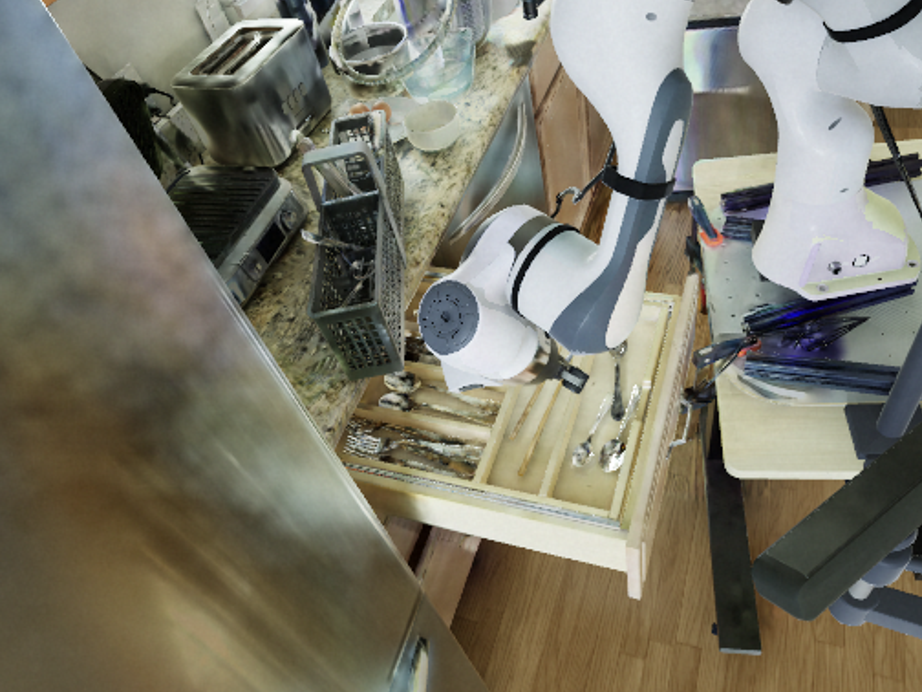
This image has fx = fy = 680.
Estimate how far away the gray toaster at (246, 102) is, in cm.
138.4
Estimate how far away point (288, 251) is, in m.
1.22
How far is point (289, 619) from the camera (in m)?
0.68
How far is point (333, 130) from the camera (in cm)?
117.1
